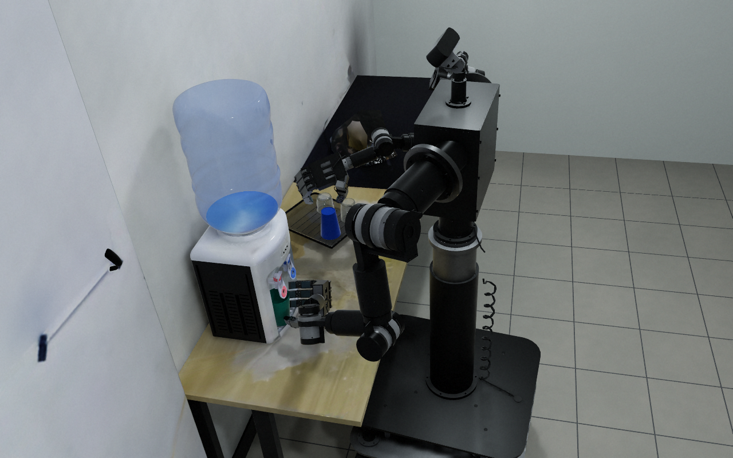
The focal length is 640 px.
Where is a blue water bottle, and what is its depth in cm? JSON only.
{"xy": [215, 137], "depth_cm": 169.5}
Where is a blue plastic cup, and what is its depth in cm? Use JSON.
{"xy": [328, 231], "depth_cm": 251.2}
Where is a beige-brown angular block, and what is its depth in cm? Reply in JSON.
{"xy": [361, 139], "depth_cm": 297.5}
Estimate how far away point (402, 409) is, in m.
2.281
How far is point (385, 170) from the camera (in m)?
2.951
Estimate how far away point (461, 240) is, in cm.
191.5
